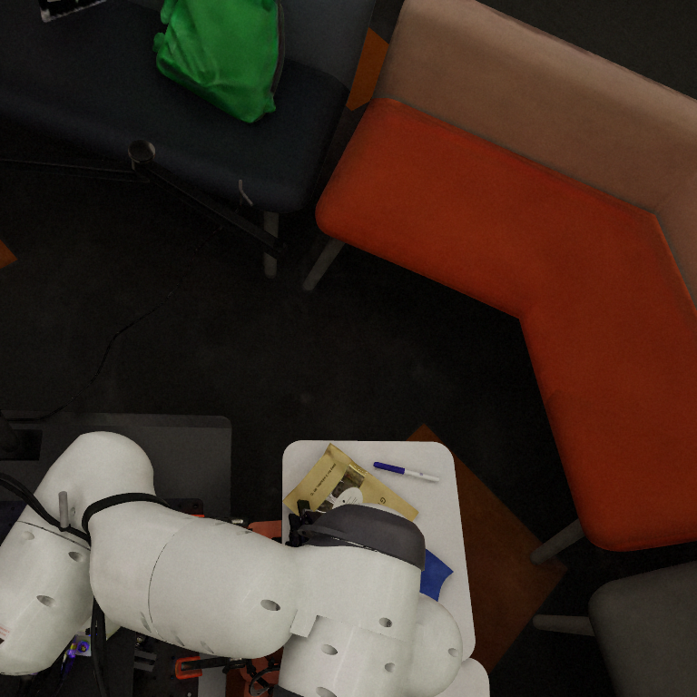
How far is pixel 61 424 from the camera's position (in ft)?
3.734

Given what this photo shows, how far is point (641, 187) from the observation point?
6.820 feet

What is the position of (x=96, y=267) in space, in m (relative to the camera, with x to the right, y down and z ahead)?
(-0.799, -0.258, 2.128)

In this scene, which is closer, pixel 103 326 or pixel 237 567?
pixel 237 567

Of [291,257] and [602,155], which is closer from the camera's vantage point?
[602,155]

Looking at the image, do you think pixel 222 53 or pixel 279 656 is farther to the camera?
pixel 222 53

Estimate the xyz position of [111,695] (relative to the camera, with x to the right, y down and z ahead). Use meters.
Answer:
(-0.332, 0.486, 0.938)

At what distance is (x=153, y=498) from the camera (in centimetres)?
66.9

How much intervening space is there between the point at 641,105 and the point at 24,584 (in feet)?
6.285

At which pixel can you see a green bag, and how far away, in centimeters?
[225,48], 183.5 centimeters

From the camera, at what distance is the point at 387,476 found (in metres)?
1.346

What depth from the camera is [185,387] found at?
79.06 inches

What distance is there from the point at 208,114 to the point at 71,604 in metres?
1.564

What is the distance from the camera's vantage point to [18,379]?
75.13 inches

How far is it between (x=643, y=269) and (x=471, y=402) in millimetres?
664

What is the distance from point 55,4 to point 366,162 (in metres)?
1.029

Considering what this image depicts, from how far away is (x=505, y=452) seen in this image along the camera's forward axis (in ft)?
7.049

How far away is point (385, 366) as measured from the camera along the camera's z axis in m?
2.196
